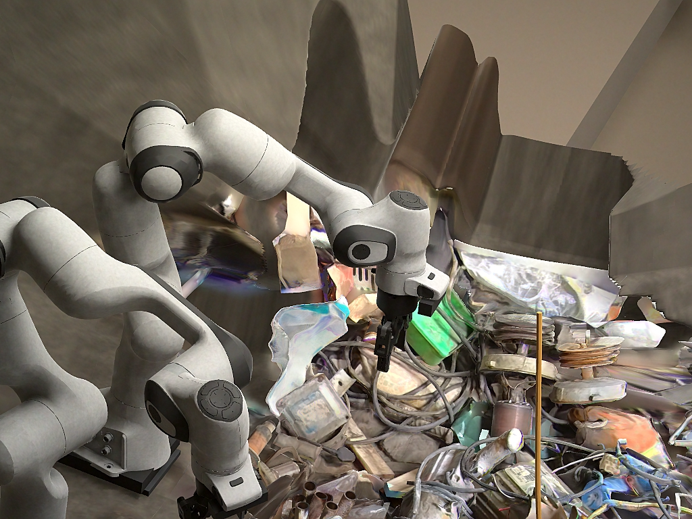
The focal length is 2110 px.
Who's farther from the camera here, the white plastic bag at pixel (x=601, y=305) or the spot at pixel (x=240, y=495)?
white plastic bag at pixel (x=601, y=305)
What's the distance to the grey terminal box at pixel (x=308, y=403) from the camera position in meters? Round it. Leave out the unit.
4.0
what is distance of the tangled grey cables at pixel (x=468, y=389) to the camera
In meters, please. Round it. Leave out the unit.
4.2
